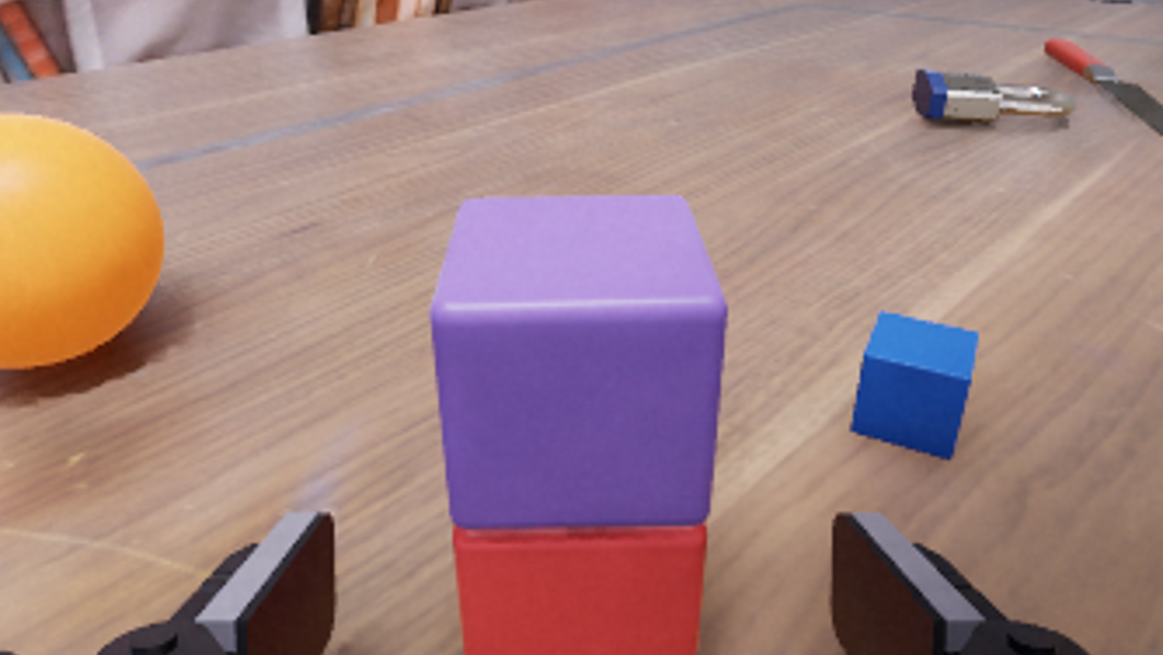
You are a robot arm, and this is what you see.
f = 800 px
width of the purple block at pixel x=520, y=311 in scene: 40 mm
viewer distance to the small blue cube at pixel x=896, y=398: 202 mm
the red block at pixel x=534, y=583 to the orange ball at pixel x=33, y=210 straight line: 169 mm
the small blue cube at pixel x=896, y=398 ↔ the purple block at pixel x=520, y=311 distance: 133 mm
